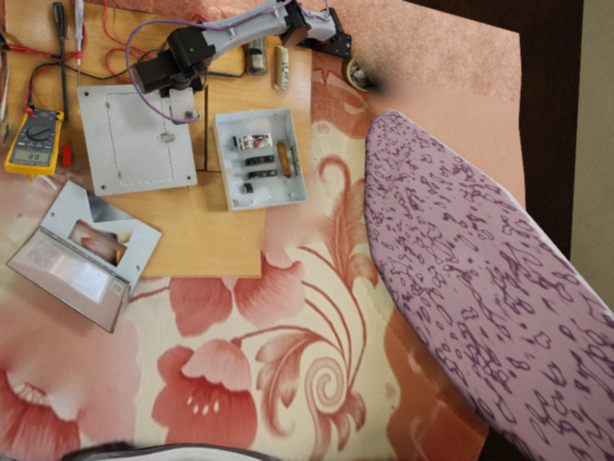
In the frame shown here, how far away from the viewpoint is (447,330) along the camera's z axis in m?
1.377

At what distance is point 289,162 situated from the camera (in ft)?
4.217

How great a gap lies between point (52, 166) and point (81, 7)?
0.418 m

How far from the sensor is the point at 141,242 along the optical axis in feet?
3.728

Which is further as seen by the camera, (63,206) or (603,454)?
(603,454)

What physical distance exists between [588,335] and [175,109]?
5.241 feet

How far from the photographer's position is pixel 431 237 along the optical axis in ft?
4.461

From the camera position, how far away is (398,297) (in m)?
1.317

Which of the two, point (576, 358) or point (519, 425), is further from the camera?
point (576, 358)

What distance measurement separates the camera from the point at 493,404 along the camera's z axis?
1.430 m

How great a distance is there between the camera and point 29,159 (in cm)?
95.6

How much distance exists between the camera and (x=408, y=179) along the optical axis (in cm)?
132.5

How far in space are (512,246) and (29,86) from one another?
147.3cm

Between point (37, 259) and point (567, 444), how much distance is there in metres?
1.772

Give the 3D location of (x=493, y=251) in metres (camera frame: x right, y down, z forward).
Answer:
(0.617, 0.070, 1.446)

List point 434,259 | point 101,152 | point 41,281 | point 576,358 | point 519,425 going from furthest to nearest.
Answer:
1. point 576,358
2. point 519,425
3. point 434,259
4. point 101,152
5. point 41,281

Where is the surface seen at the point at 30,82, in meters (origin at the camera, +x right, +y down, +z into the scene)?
(-0.660, -0.354, 1.045)
